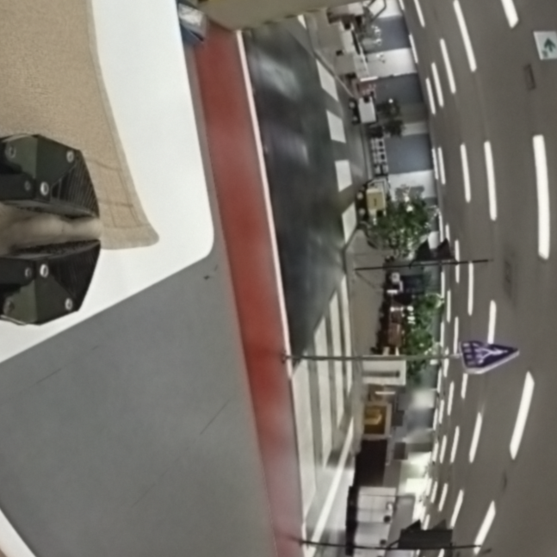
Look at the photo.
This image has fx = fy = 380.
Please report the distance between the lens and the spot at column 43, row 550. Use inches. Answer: Roughly 36.2 in.
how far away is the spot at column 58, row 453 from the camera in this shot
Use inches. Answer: Approximately 42.0 in.
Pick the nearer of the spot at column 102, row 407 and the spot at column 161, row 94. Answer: The spot at column 161, row 94, by the look of it.
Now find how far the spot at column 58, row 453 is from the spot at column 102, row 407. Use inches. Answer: It's about 10.4 in.
